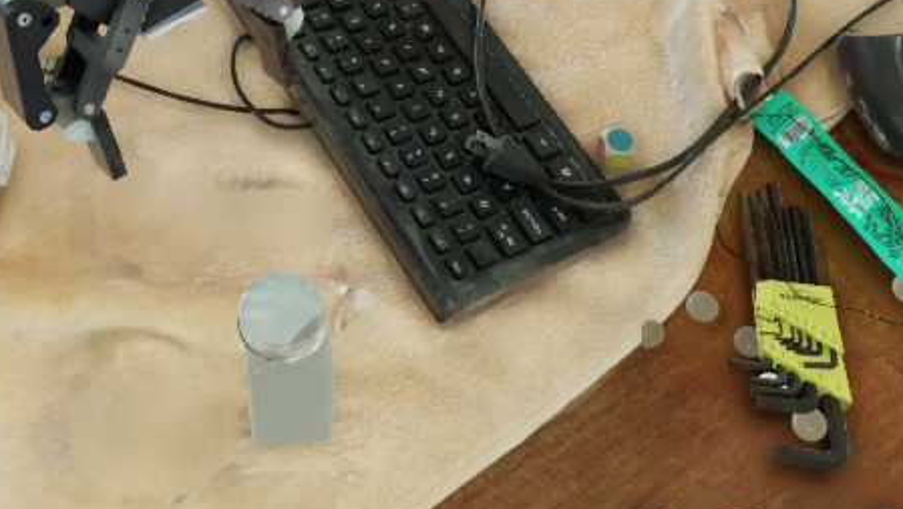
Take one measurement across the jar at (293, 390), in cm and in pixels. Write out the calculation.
Real size ≈ 4.3 cm
Opposite edges: (247, 396), (333, 386)
Size in pixels = √((333 − 247)² + (396 − 386)²) = 87 px
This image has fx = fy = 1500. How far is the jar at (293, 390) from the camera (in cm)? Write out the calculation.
Depth = focal length × real size / size in pixels = 1500 × 4.3 / 87 = 74.1 cm
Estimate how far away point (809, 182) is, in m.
0.94
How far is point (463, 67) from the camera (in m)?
0.93
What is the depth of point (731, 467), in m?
0.82
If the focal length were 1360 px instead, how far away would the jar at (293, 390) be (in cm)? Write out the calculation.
Depth = focal length × real size / size in pixels = 1360 × 4.3 / 87 = 67.2 cm
